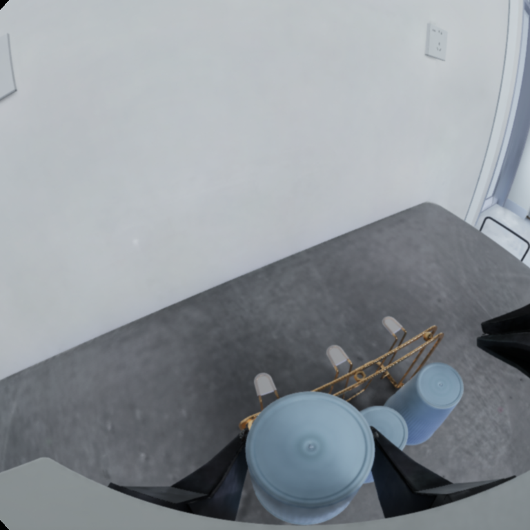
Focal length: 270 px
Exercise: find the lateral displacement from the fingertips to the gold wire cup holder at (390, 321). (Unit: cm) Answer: 10.4 centimeters right
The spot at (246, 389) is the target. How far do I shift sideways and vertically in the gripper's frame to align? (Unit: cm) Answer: 8.6 centimeters left / 12.9 centimeters down
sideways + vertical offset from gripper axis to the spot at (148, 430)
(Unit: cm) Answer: 23.7 centimeters left / 18.2 centimeters down
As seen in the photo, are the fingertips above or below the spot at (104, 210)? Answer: below
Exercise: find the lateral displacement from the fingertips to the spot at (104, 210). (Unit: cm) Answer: 29.8 centimeters left
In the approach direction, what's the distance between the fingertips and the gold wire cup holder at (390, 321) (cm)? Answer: 18.5 centimeters
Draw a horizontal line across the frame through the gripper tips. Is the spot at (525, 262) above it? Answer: yes
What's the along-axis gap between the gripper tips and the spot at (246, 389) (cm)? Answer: 24.6 centimeters
